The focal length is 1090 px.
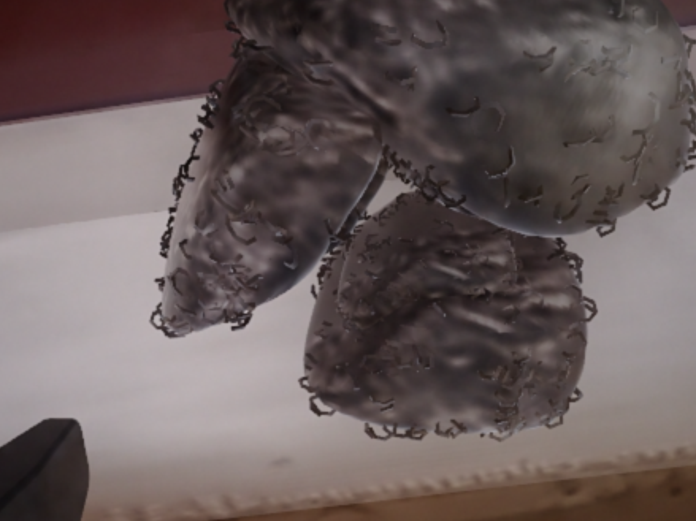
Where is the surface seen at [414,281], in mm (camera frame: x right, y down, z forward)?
(10, 3, 169)

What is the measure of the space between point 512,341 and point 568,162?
0.04 meters

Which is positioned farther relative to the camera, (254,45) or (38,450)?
(254,45)

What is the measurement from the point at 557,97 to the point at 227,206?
0.151 feet

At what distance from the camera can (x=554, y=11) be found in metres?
0.14

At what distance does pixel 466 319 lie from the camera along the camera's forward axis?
0.17 meters

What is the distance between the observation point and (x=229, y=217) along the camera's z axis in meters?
0.15

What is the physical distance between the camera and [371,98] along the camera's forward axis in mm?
137

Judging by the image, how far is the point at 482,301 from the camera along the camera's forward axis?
0.17m

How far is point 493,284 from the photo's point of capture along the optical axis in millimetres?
173

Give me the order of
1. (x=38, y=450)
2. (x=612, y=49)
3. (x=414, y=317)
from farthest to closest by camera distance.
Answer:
(x=414, y=317), (x=612, y=49), (x=38, y=450)

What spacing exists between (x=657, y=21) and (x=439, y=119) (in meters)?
0.04

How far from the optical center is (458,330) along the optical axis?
16.8cm

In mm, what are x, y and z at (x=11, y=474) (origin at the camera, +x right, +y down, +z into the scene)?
(-35, 22, 115)

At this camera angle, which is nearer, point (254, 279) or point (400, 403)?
point (254, 279)

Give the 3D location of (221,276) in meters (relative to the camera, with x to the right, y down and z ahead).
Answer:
(-0.018, 0.002, 0.154)

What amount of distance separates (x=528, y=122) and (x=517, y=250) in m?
0.04

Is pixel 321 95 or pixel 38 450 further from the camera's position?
pixel 321 95

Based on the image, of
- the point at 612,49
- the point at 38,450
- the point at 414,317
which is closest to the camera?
the point at 38,450

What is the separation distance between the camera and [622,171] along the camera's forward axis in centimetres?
15.5

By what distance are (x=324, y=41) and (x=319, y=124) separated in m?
0.01

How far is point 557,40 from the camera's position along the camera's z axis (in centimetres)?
14.1

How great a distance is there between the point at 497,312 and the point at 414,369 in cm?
1.6
